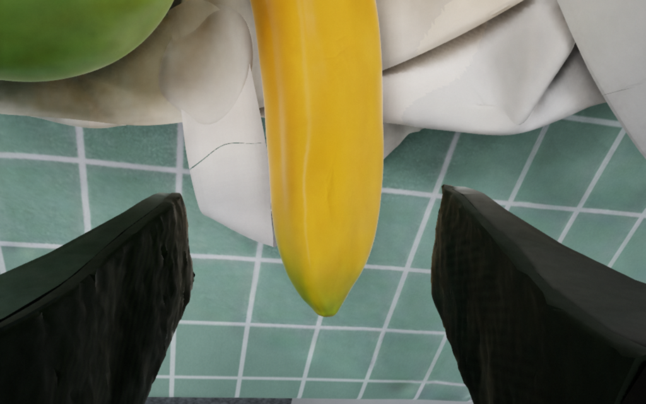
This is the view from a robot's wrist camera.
How far does the yellow banana at (x=299, y=47) lie from the point of view of this shot, in mm? Answer in a sentence.
Measured from the camera, the yellow banana at (x=299, y=47) is 131 mm away.
How far is the point at (x=257, y=144) from where the picture was taken, in mm? Answer in a sentence.
Seen from the camera, the point at (x=257, y=144) lies at a depth of 162 mm.
So how far away from us is the point at (x=80, y=401) in this picture, in mm? Answer in a sentence.
The point at (x=80, y=401) has a depth from the camera of 70 mm.
depth from camera for the point at (x=48, y=224)
In mm, please. Answer in a sentence.
Measured from the camera, the point at (x=48, y=224) is 223 mm away.
Depth to the point at (x=359, y=341), please. In mm, please. Tell me briefly.
The camera depth at the point at (x=359, y=341) is 294 mm.
Find the real distance, not the image one, between the point at (x=48, y=224) and the yellow banana at (x=299, y=47). In mm, please. Answer in a sentence.
A straight line from the point at (x=48, y=224) to the yellow banana at (x=299, y=47) would be 155 mm long.
